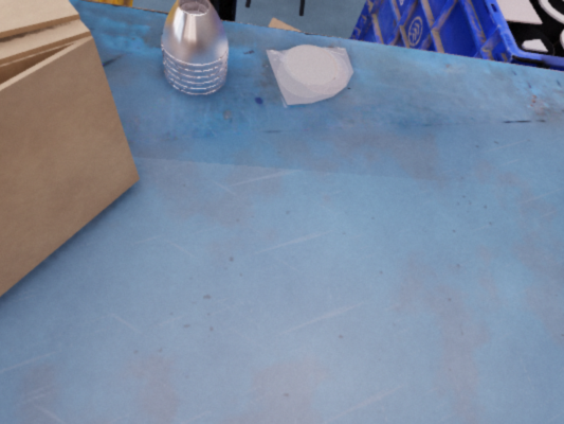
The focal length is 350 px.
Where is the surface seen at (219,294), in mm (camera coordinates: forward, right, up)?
(314, -56, -74)

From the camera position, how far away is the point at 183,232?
33.1 cm

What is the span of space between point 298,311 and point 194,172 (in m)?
0.173

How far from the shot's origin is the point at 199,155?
37.0 cm

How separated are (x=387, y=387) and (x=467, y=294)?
131 millimetres

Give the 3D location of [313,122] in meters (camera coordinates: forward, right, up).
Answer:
(0.420, 0.038, 0.107)

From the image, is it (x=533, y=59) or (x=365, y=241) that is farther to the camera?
(x=533, y=59)

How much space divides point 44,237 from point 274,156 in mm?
227

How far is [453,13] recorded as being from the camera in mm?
754

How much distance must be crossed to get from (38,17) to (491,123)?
50.9cm

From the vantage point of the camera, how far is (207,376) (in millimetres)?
284

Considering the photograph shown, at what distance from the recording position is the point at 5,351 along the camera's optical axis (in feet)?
0.867

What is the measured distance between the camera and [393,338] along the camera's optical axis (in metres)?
0.328

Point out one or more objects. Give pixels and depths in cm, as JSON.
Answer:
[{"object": "white disc", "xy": [317, 70], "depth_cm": 44.1}, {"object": "stacked reflector", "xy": [208, 42], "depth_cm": 35.1}]

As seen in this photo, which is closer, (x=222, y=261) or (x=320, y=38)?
(x=222, y=261)

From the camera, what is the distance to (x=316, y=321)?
32.1cm

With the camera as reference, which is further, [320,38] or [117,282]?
[320,38]

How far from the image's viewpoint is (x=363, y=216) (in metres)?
0.378
